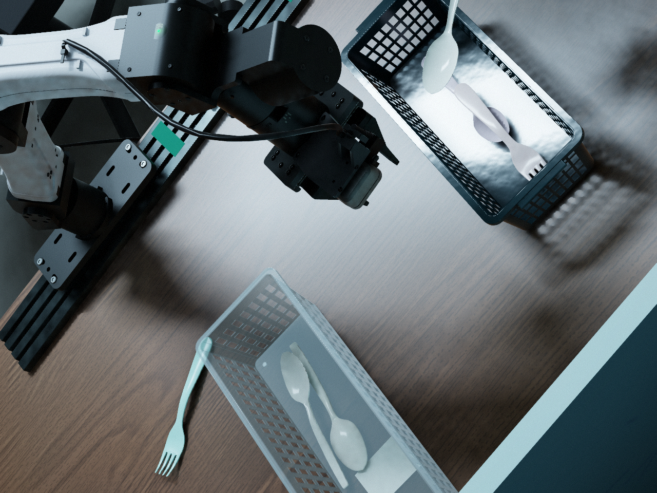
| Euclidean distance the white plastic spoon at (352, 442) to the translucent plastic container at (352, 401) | 0.05 m |
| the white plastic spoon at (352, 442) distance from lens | 1.31 m |
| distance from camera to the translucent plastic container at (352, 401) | 1.34 m |
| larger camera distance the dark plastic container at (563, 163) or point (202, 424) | point (202, 424) |
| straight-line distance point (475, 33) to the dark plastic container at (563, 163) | 0.19 m |
